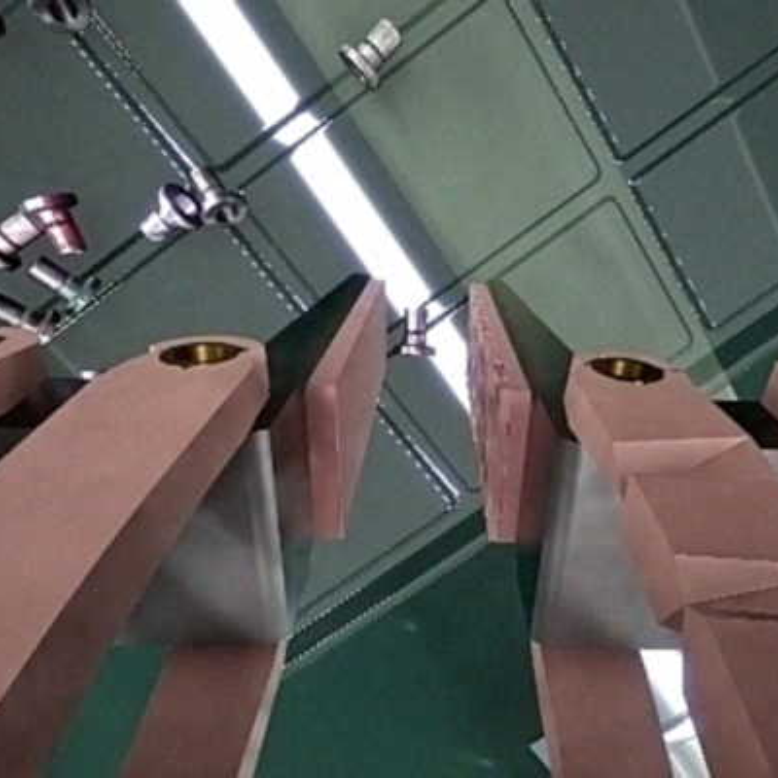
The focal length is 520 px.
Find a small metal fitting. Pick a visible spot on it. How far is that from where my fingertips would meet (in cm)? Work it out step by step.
Where the fingertips would meet: pixel (426, 329), depth ≈ 10.6 cm
Small metal fitting: pixel (419, 339), depth ≈ 11.3 cm
Ahead = object depth - fingertip depth = 11.3 - 10.6 = 0.7 cm
Right of the fingertips ≈ -0.2 cm
Down from the fingertips ≈ 0.1 cm
Total distance = √(ahead² + right² + down²) = √(0.7² + (-0.2)² + 0.1²) = 0.7 cm
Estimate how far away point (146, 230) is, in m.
0.103
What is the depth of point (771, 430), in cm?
4.5
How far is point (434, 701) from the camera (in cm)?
15.4
